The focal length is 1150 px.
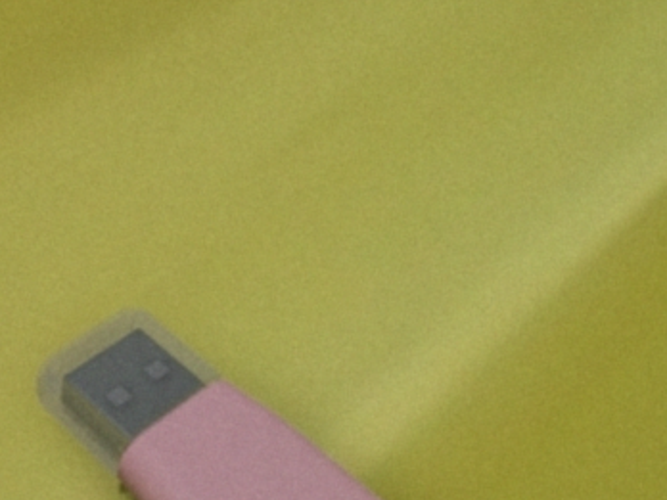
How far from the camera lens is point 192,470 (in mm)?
116

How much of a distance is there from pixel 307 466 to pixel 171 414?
0.049ft

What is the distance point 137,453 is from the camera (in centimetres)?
11.7

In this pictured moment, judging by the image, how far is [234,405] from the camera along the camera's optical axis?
0.124m

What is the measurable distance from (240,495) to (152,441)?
0.034 ft

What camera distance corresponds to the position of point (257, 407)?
0.408 feet

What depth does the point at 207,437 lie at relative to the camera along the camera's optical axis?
120 mm

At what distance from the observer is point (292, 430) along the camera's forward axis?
0.124m

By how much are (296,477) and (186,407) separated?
0.044 feet

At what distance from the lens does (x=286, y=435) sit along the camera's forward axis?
122mm

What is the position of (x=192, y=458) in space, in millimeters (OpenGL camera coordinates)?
(-14, -21, -117)

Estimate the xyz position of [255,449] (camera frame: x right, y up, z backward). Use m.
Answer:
(-0.008, -0.021, -0.120)

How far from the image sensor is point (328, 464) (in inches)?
4.77

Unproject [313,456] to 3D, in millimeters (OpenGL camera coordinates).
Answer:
(-2, -21, -121)

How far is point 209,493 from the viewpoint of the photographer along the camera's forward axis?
115mm
